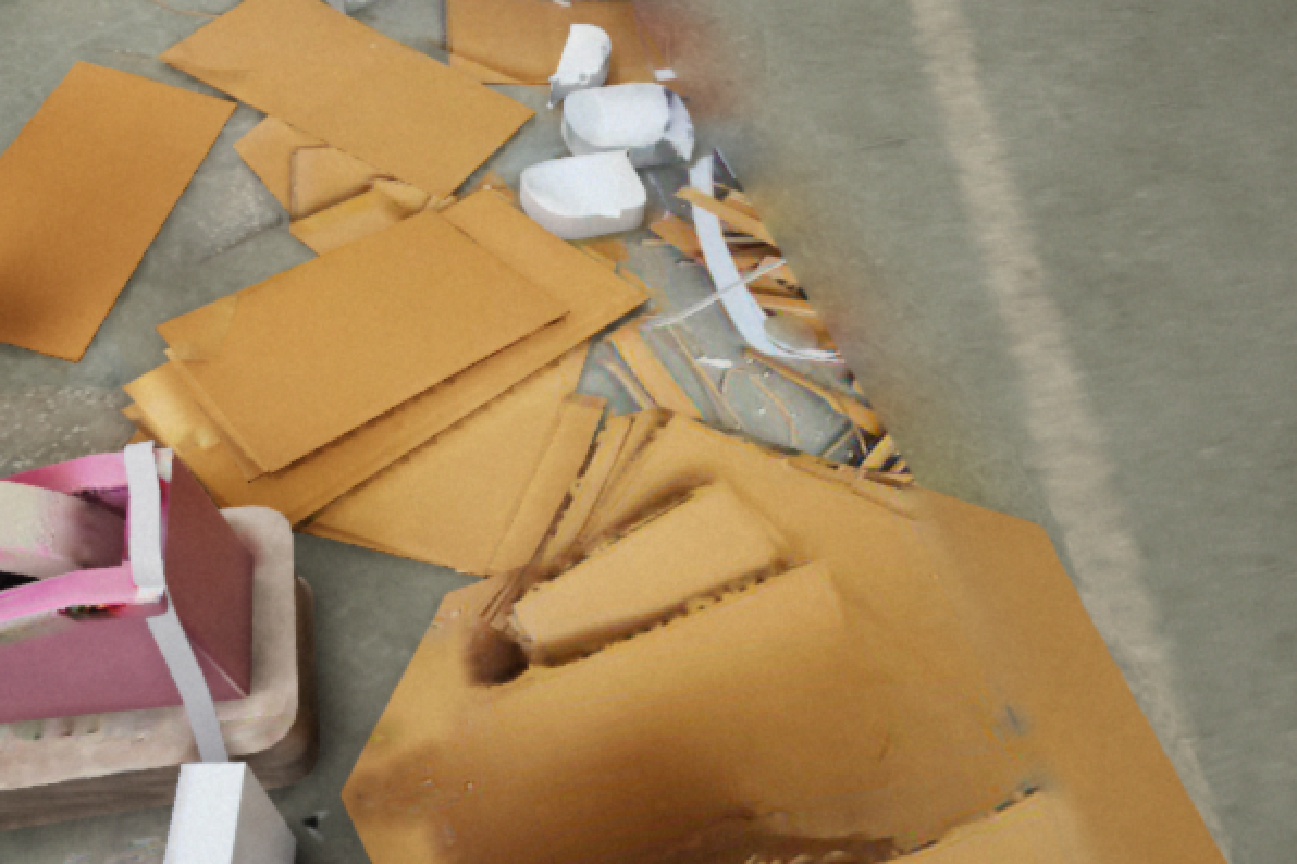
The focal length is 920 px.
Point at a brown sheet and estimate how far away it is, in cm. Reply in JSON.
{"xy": [51, 294], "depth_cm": 56.0}
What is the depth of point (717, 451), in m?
0.52
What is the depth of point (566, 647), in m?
0.44
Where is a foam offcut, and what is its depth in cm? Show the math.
Location: (658, 112)
Endpoints: (561, 125), (691, 125)
Size in pixels = 691 − 561 = 130 px
Actual size ≈ 9.3 cm
Distance = focal length × actual size / size in pixels = 920 × 9.3 / 130 = 65.8 cm
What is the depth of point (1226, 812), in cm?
47.5
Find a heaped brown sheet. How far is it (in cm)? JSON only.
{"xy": [386, 434], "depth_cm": 52.9}
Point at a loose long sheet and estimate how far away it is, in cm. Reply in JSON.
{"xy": [423, 120], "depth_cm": 66.4}
